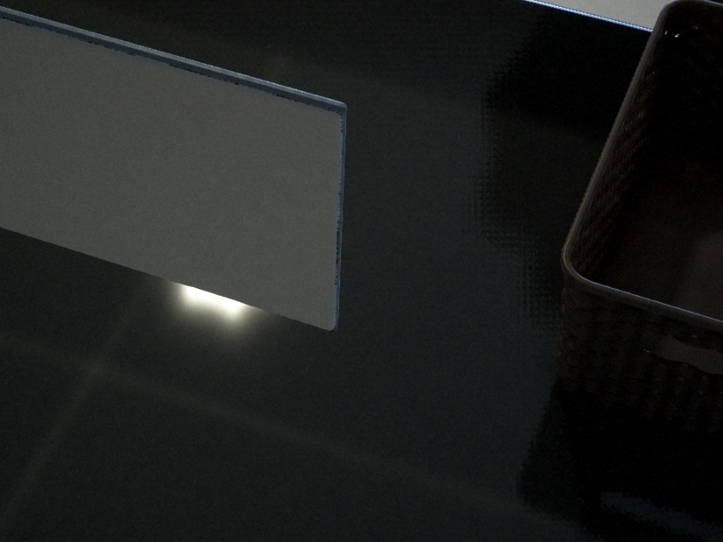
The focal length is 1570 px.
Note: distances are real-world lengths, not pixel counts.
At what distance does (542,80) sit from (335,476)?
33.3 centimetres

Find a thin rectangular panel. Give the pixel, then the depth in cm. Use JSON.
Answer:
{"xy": [95, 157], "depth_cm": 44.7}

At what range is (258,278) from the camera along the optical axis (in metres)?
0.461

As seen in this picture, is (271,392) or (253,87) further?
(271,392)

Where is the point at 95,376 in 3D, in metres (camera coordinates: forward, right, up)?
(0.855, -0.145, -0.058)

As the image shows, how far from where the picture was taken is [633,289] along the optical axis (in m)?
0.905

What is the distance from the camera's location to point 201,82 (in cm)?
40.9

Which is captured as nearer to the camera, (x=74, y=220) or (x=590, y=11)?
(x=74, y=220)

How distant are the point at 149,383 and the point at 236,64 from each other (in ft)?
0.858

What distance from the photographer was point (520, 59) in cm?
103.2

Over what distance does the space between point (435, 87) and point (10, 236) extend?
0.948 feet

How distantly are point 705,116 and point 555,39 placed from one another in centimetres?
12.9

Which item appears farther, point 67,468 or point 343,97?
point 343,97

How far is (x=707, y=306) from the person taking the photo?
89.8cm

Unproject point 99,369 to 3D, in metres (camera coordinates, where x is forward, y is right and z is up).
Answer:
(0.858, -0.144, -0.054)

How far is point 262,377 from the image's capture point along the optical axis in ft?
2.815

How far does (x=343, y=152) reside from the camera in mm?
412

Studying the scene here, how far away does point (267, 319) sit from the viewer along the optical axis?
34.83 inches
